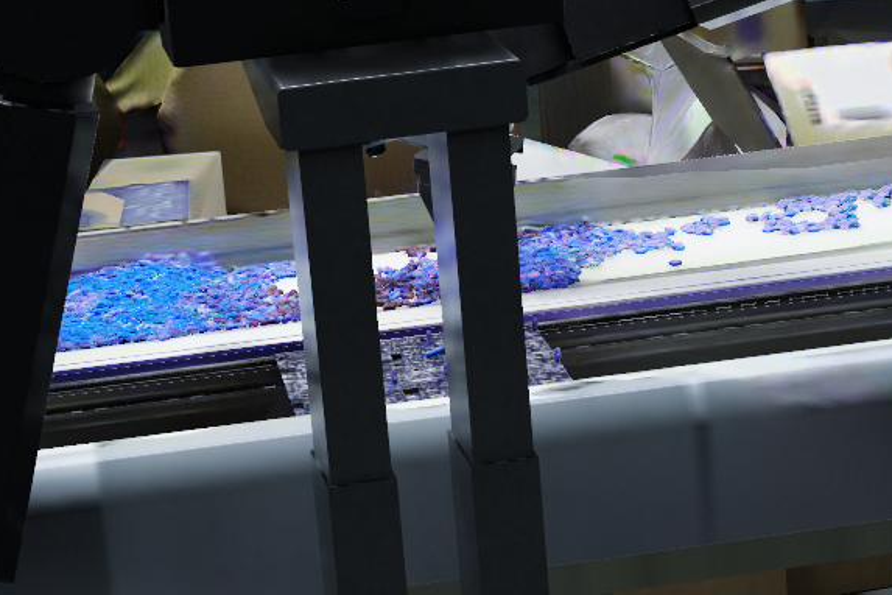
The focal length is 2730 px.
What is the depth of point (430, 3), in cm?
177.3
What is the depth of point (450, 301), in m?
1.771
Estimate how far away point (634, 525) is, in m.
2.052
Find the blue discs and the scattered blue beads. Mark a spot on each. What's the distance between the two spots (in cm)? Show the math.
Blue discs: pixel (814, 203), depth ≈ 248.4 cm
Scattered blue beads: pixel (788, 228), depth ≈ 240.6 cm
Offset in the image plane ≈ 4.2 cm
Depth offset = 248.4 - 240.6 = 7.8 cm
Total distance = √(offset in the image plane² + depth offset²) = √(4.2² + 7.8²) = 8.9 cm
